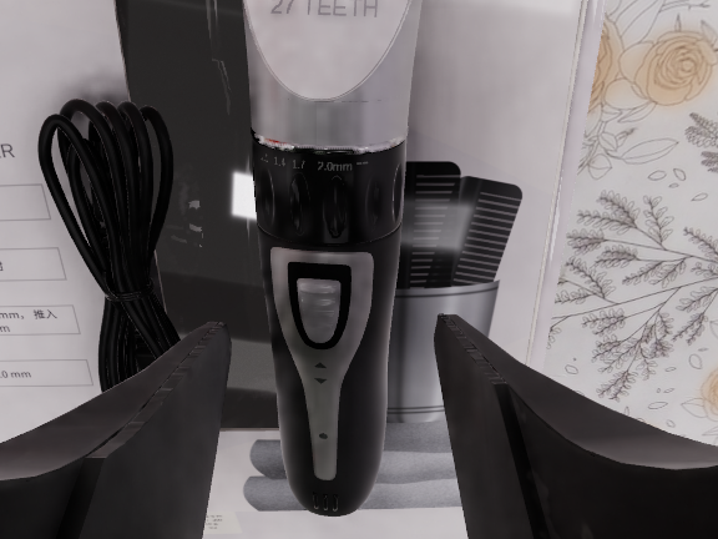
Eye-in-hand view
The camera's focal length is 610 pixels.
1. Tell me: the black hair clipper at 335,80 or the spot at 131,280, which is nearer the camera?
The black hair clipper at 335,80 is closer.
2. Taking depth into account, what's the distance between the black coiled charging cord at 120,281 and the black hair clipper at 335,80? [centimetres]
Around 8.7 cm.
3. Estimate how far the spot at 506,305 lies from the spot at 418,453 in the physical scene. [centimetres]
Around 6.7 cm.
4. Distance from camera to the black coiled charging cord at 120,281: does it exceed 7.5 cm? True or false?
true
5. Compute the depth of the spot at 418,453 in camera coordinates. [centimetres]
Close to 22.2 cm.
